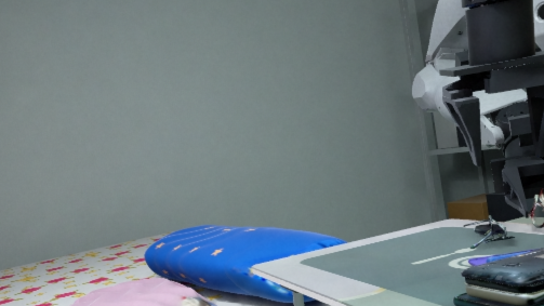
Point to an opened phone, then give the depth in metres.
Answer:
(488, 284), 0.513 metres

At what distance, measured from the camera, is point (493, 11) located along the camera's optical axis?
550 millimetres

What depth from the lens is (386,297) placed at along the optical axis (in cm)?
60.9

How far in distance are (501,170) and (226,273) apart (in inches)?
22.03

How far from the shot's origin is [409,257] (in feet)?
2.572

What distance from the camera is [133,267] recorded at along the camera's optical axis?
1.925m

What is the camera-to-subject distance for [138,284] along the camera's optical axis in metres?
1.329

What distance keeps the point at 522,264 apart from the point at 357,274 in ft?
0.817

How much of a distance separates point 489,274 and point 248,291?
70.9 cm

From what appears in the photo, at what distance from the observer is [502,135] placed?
3.218ft

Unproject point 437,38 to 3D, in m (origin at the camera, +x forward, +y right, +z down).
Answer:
(1.341, 0.370, -0.256)

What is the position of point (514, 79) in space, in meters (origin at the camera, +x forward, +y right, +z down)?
(0.553, 0.223, -0.066)

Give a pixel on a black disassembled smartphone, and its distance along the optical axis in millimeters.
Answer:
[527,266], 513 millimeters

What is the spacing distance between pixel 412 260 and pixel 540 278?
28.6cm

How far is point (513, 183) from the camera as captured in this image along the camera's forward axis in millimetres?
849

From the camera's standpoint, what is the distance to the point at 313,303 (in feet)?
3.737
